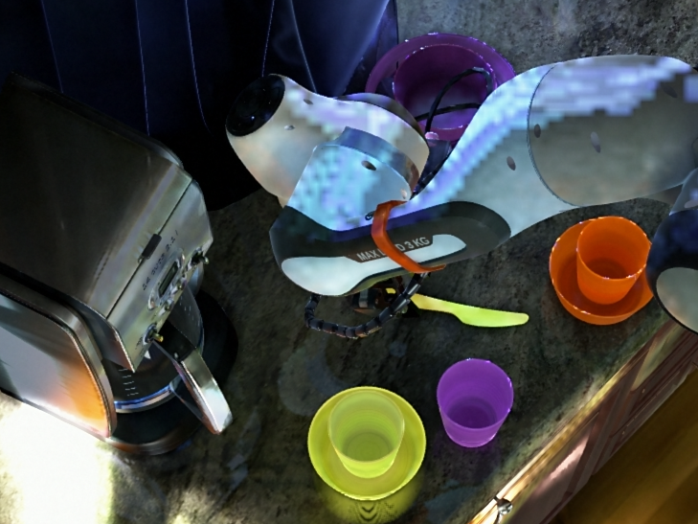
- Please report the distance between the lens and the purple cup @ column 481, row 403. Use cm. Leave out the unit.
= 147
- how far away is the orange cup @ column 628, row 247 from the camera in this shot
Use cm. Leave out the unit.
= 150
- What distance is the spot at pixel column 186, row 117 from the camera at? Use cm. Leave out the unit.
= 156
